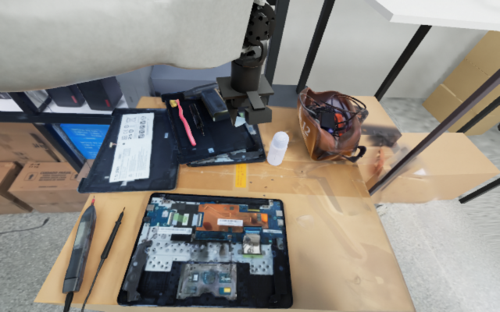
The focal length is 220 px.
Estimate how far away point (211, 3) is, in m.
0.23
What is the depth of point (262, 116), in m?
0.37
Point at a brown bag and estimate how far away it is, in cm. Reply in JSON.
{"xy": [319, 143], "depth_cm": 53.1}
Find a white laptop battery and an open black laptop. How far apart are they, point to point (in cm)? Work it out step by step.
White laptop battery: at (135, 155), depth ≈ 53.8 cm
Open black laptop: at (206, 236), depth ≈ 42.9 cm
Difference in the image plane ≈ 25.5 cm
Depth difference = 53.8 - 42.9 = 10.9 cm
Distance = √(difference in the image plane² + depth difference²) = √(25.5² + 10.9²) = 27.7 cm
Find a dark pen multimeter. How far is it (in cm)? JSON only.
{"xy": [79, 246], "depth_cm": 38.7}
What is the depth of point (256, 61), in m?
0.36
